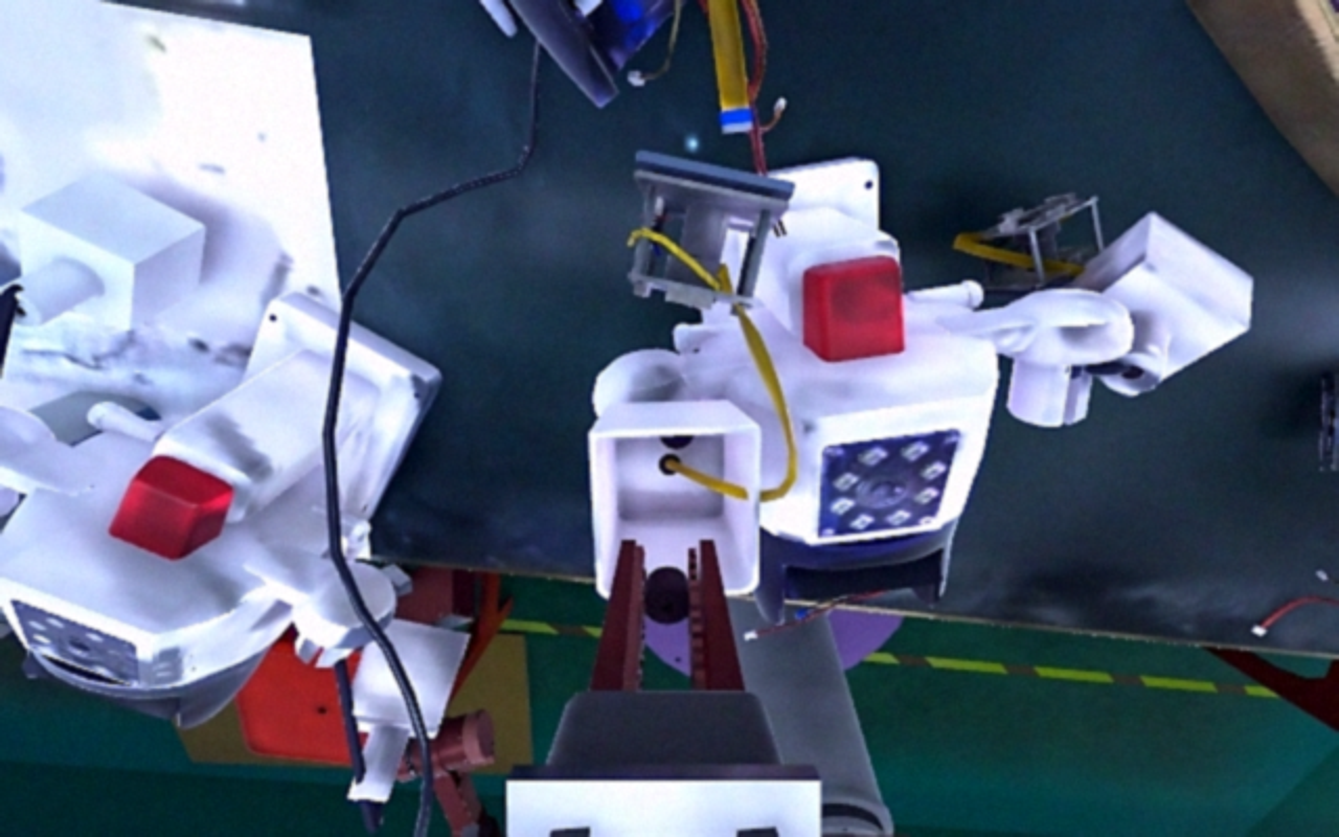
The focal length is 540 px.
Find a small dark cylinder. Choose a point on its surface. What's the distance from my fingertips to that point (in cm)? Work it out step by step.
Where the fingertips would meet: at (667, 574), depth ≈ 14.9 cm
Small dark cylinder: at (664, 597), depth ≈ 13.9 cm
Ahead = object depth - fingertip depth = 13.9 - 14.9 = -1.0 cm
Right of the fingertips ≈ -0.1 cm
Down from the fingertips ≈ 0.3 cm
Straight-line distance = √(ahead² + right² + down²) = √((-1.0)² + (-0.1)² + 0.3²) = 1.0 cm
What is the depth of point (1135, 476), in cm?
40.7
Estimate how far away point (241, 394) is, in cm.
28.3
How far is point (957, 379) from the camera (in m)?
0.182
